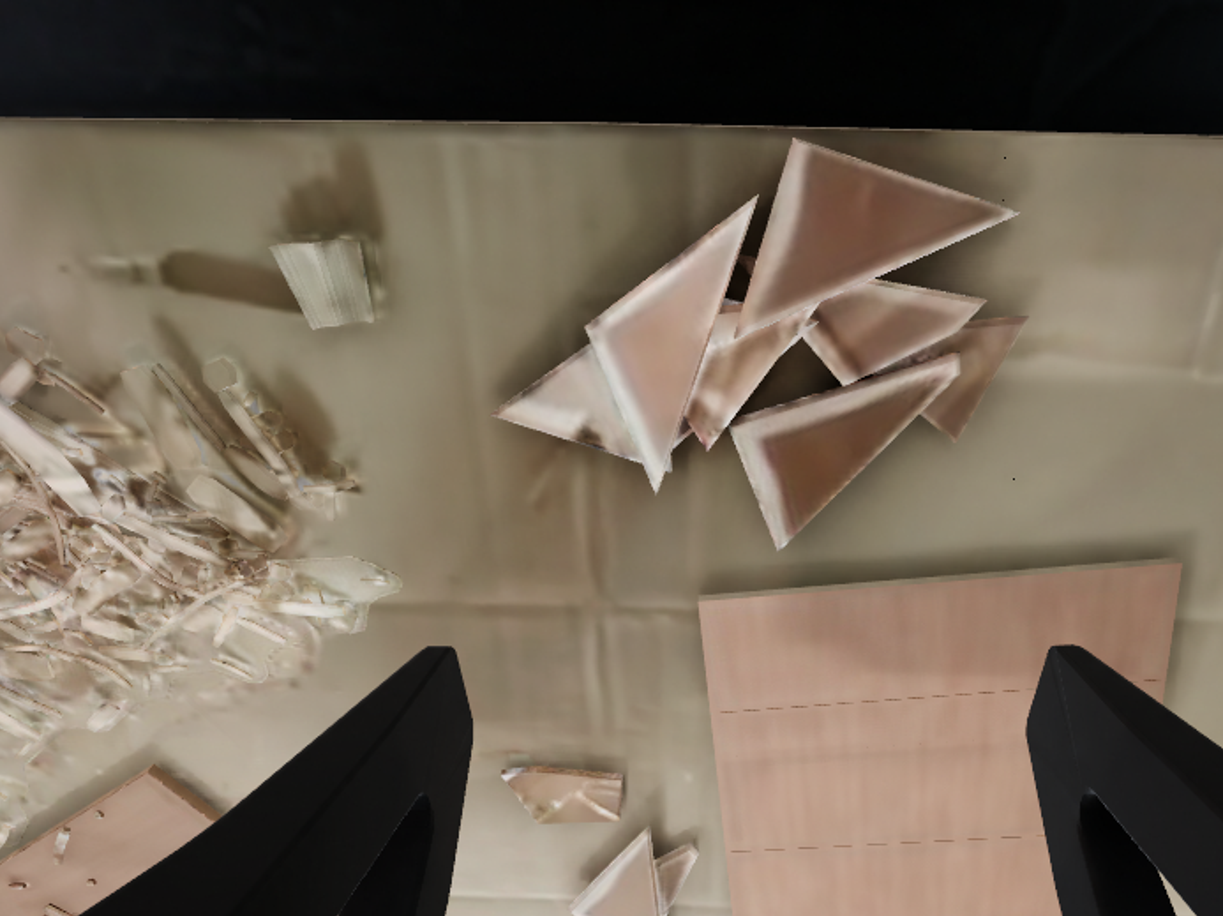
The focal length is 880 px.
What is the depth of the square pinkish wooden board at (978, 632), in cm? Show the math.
Actual size ≈ 12.0 cm
Edge pixels: (704, 654), (1175, 617)
Size in the image = √((1175 - 704)² + (654 - 617)²) = 472 px
Distance from the camera = focal length × actual size / size in the image = 880 × 12.0 / 472 = 22.4 cm
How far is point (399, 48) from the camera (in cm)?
17.2
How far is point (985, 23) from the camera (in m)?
0.17
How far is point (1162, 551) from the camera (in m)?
0.22
